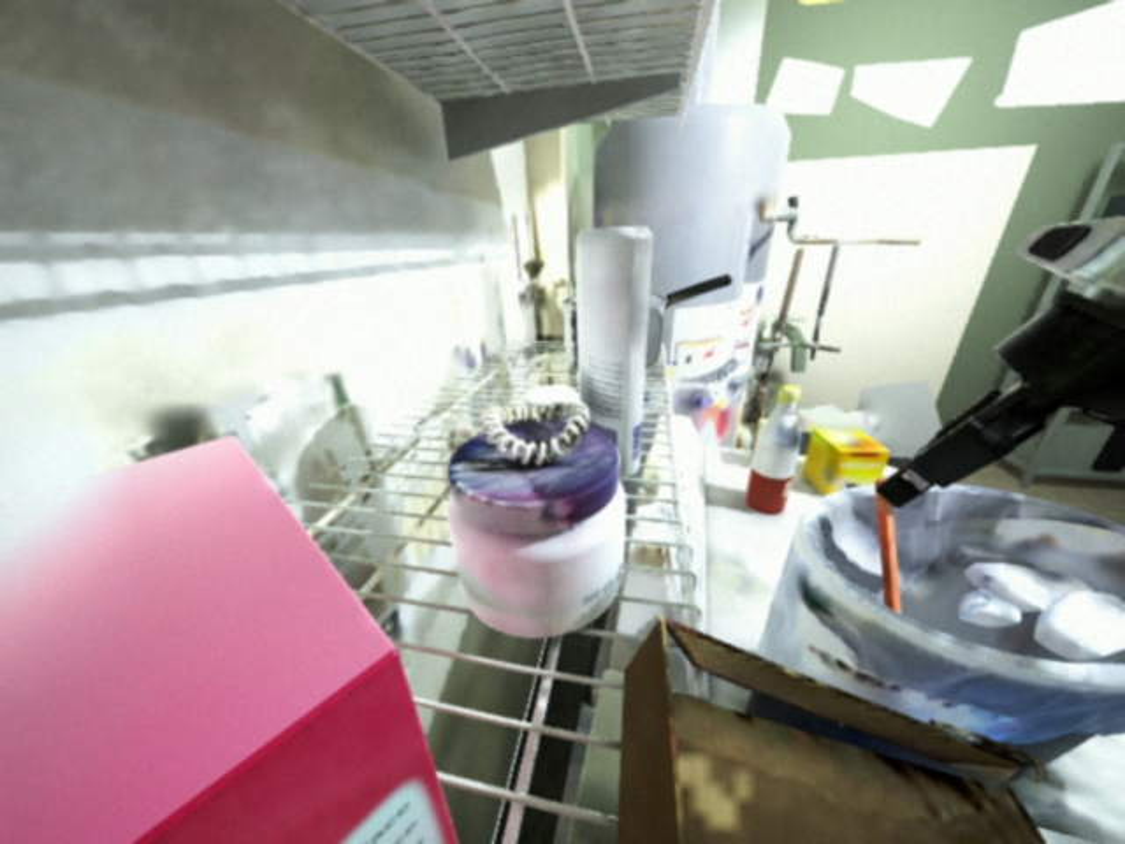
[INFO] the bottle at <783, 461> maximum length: 10 inches
